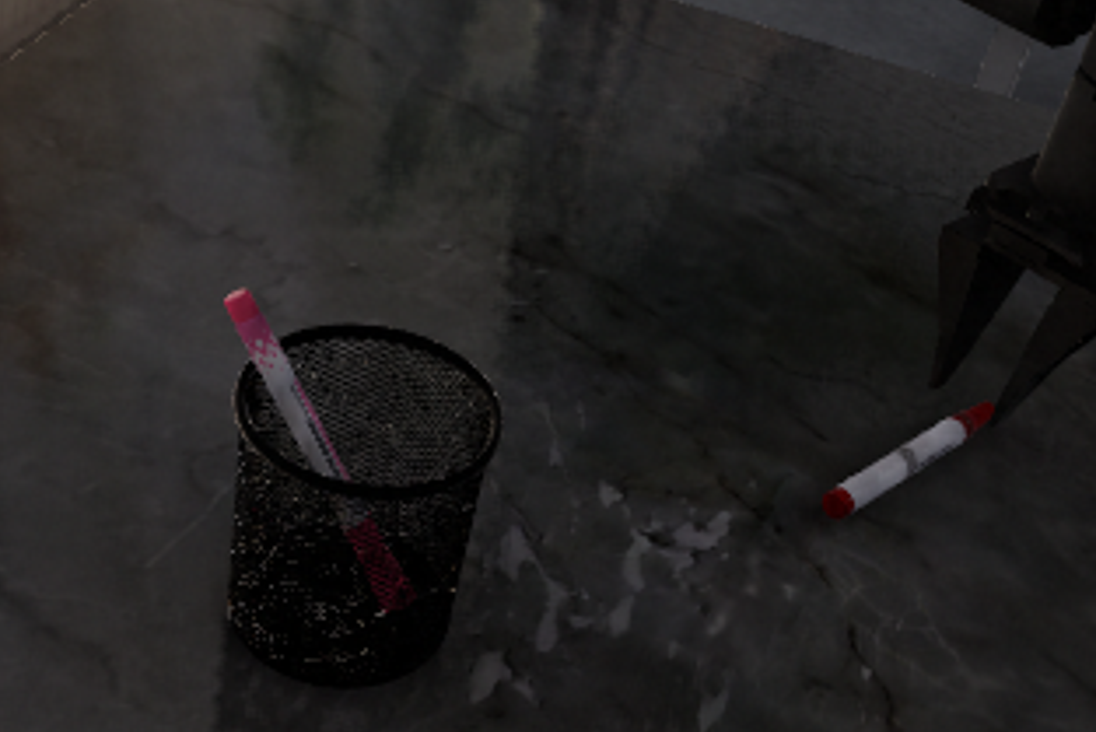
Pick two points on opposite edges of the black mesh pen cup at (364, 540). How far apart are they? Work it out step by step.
True size ≈ 12.9 cm
Edges: (359, 689), (372, 325)
Size in the image = √((372 − 359)² + (689 − 325)²) = 364 px
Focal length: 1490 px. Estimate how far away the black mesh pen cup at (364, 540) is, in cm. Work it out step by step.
Distance from the camera = focal length × true size / size in the image = 1490 × 12.9 / 364 = 52.8 cm
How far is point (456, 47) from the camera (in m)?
0.963
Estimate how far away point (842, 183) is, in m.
0.929
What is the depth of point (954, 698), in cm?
59.0
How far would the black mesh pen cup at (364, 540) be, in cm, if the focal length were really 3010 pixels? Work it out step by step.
Distance from the camera = focal length × true size / size in the image = 3010 × 12.9 / 364 = 106.7 cm
